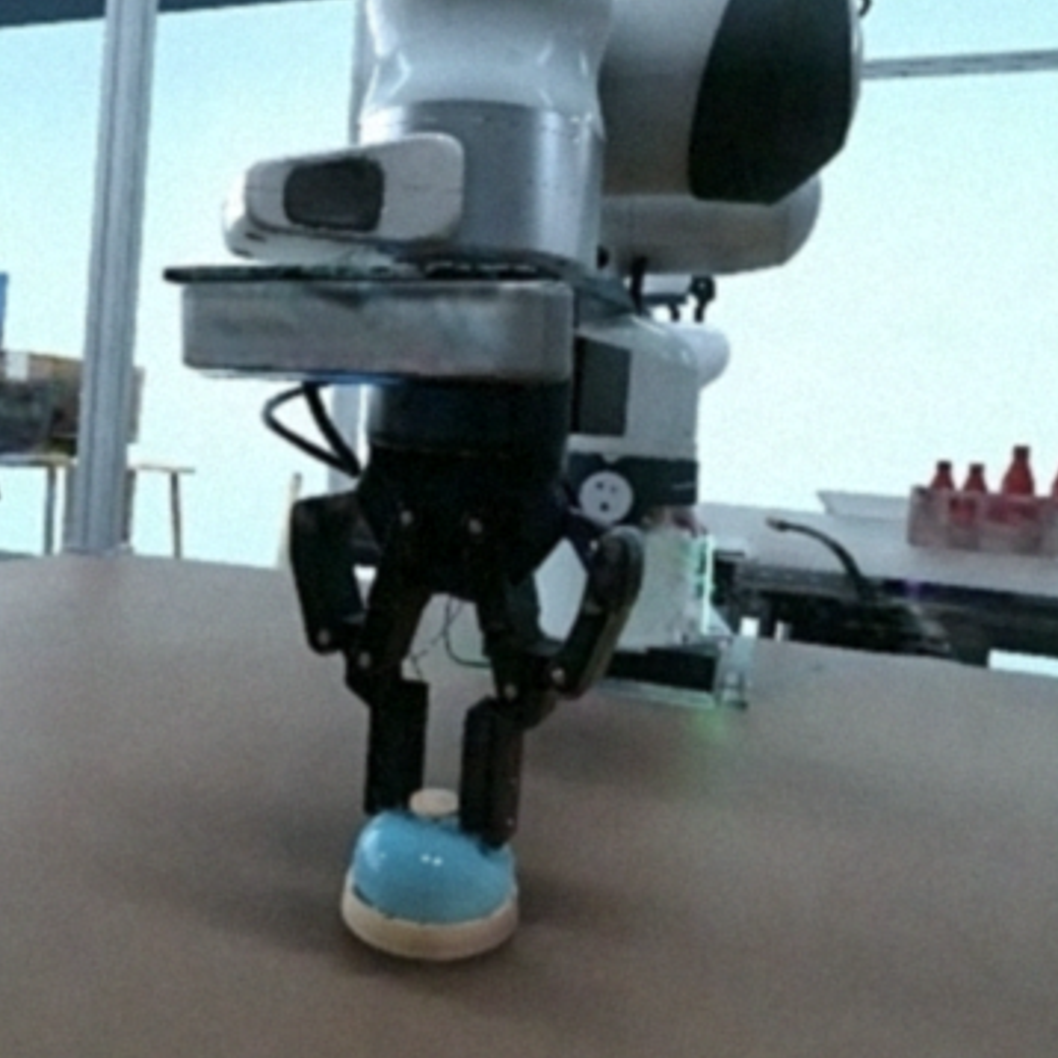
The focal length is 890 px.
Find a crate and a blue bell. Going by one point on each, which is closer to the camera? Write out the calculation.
Crate: at (982, 515), depth ≈ 174.5 cm
Blue bell: at (403, 858), depth ≈ 31.3 cm
Compare the depths: 31.3 < 174.5
Closer to the camera: blue bell
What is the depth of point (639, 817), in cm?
43.2
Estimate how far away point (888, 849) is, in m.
0.42
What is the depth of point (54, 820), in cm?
38.7
